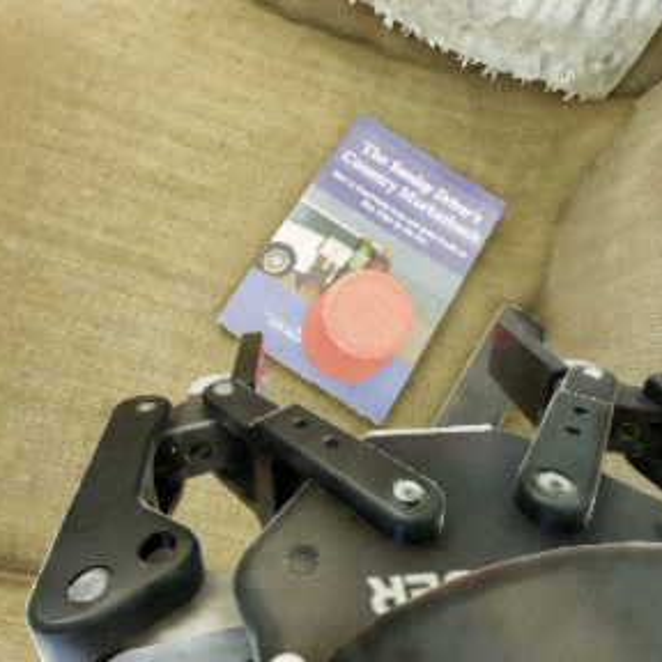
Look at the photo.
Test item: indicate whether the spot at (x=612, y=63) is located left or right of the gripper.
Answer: right
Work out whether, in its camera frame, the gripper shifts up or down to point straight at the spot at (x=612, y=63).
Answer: up
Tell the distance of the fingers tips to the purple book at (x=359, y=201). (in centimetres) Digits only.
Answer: 22.8
